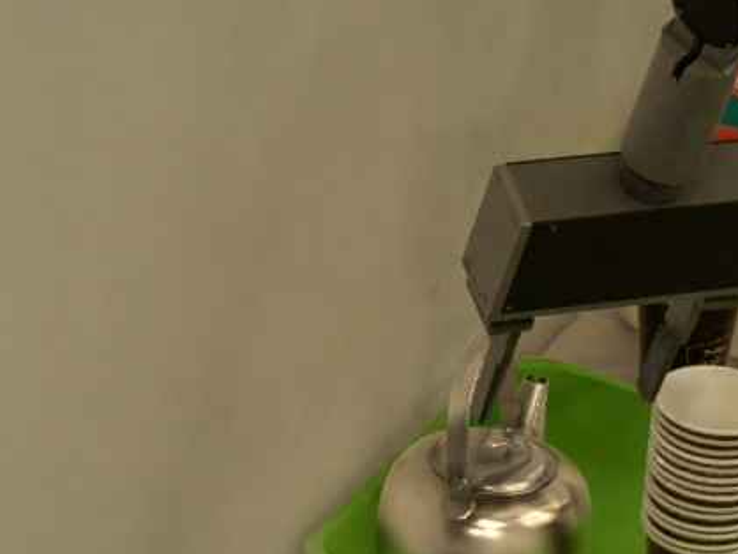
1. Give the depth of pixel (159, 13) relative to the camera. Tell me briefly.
Pixel (159, 13) sits about 7.5 ft away.
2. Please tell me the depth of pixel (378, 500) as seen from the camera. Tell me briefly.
About 8.8 ft from the camera.
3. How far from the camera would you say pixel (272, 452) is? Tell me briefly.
Approximately 8.4 ft.
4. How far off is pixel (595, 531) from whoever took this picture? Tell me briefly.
I'd estimate 9.0 ft.
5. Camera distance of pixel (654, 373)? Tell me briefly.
About 8.1 ft from the camera.
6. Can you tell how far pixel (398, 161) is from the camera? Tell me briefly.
Roughly 8.6 ft from the viewpoint.
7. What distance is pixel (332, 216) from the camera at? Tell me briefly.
That's 8.4 ft.
